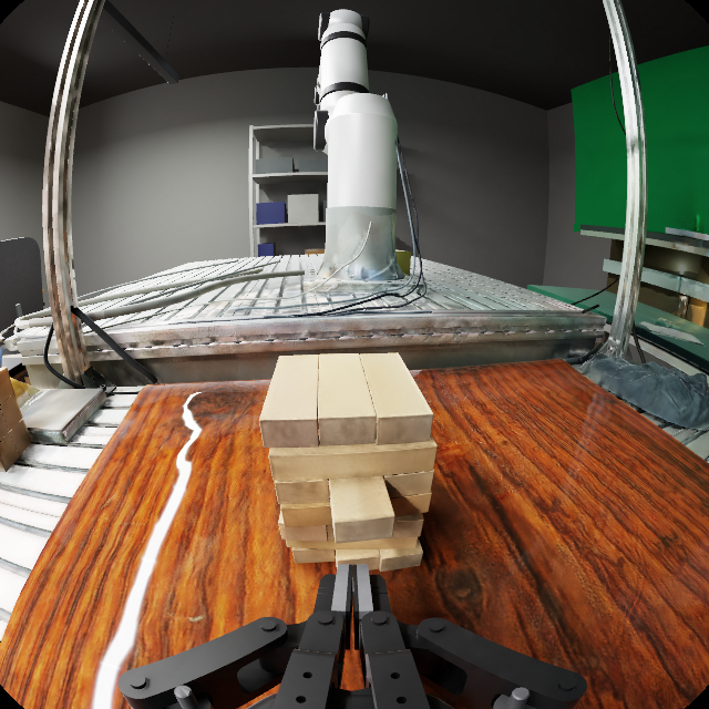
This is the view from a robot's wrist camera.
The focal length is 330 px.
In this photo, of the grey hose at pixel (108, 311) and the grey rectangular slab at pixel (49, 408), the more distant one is the grey hose.
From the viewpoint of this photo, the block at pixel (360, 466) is 0.142 m away.
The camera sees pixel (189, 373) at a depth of 0.406 m.
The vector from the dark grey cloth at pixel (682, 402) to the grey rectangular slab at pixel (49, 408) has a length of 0.776 m.
